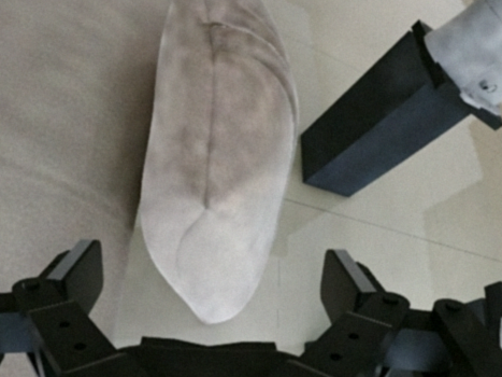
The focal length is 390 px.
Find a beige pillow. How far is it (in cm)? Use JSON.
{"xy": [194, 177], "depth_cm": 19.2}
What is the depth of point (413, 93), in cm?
60.5
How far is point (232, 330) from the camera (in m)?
0.671
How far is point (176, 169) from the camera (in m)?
0.211
